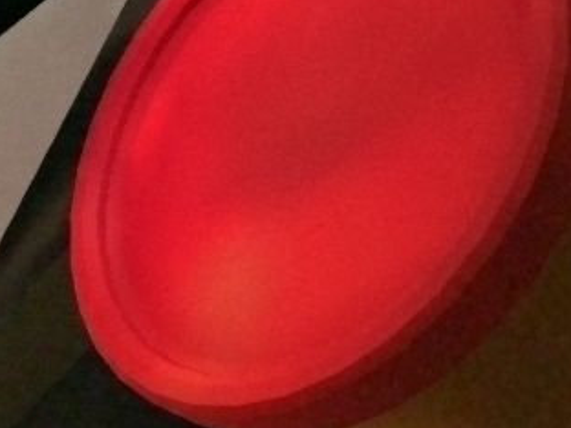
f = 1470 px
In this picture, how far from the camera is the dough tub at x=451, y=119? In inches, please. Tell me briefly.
Depth: 5.6 inches.
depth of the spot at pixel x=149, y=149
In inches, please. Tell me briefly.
About 6.6 inches.
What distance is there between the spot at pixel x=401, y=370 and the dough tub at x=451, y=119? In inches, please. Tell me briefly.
roughly 1.0 inches
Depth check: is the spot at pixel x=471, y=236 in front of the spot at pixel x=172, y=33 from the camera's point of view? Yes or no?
Yes
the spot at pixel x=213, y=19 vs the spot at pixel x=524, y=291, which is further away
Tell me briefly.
The more distant is the spot at pixel x=213, y=19.
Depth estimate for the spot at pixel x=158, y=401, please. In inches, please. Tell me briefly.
About 5.8 inches.
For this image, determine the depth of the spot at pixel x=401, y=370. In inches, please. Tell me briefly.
The spot at pixel x=401, y=370 sits about 5.3 inches away.
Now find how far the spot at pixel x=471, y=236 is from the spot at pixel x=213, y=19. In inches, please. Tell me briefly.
It comes to 2.1 inches.
